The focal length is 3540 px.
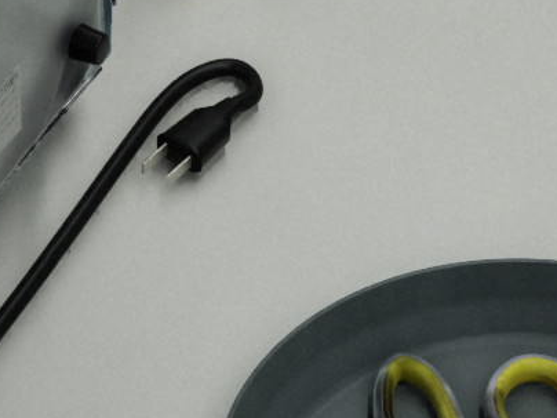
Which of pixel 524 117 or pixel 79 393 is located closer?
pixel 79 393

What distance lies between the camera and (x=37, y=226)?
1465mm

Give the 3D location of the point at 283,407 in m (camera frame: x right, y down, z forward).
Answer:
(0.002, 0.077, 1.380)

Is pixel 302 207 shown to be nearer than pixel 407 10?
Yes

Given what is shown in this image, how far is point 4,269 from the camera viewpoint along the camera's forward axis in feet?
4.744

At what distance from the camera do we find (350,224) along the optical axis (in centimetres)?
147.4

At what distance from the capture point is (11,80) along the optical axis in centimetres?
137.2

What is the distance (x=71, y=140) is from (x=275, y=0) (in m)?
0.129

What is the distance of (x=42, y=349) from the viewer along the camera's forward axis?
55.67 inches

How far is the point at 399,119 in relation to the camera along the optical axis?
152.3 cm

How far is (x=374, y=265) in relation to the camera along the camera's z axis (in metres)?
1.457

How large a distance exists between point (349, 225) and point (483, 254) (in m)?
0.057

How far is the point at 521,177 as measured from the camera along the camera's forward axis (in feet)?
4.919

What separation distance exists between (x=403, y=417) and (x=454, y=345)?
4.5cm

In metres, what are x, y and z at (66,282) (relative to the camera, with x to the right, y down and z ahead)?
(-0.086, 0.030, 1.442)

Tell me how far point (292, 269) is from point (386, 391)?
0.091 meters

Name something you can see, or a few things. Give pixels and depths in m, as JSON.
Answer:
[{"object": "black power cord", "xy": [181, 141], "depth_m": 1.481}]

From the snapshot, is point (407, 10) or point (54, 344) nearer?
point (54, 344)
